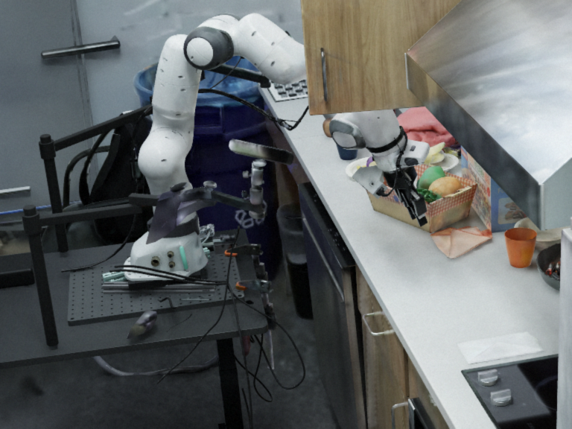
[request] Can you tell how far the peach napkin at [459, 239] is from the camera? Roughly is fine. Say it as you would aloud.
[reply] three hundred sixteen centimetres
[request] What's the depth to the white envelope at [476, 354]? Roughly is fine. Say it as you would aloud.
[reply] two hundred sixty-five centimetres
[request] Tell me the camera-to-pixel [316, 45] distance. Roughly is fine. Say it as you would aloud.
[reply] two hundred fifty-nine centimetres
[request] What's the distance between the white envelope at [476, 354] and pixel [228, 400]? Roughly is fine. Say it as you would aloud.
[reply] one hundred centimetres
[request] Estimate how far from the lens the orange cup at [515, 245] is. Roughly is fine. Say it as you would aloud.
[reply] two hundred ninety-seven centimetres
